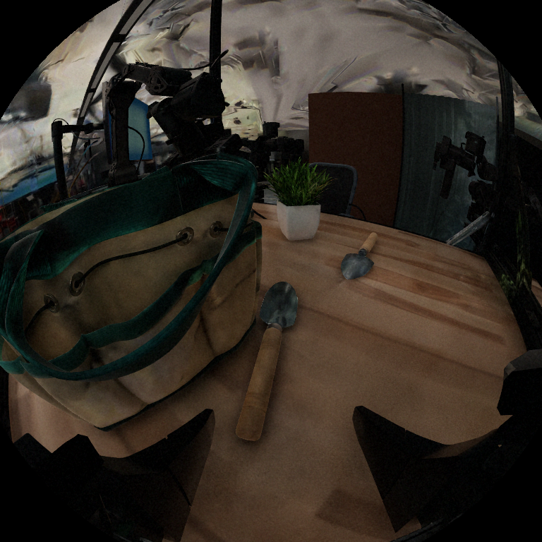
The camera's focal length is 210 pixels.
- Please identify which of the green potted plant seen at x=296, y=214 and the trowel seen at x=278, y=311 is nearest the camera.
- The trowel sits closer.
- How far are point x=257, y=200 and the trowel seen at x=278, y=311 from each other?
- Close to 30.0 in.
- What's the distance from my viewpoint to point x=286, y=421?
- It's roughly 4.8 in from the lens.
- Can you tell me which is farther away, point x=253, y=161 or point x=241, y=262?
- I'd go with point x=253, y=161.
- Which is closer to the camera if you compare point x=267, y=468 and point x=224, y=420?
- That would be point x=267, y=468.
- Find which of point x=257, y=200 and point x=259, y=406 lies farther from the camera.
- I think point x=257, y=200.
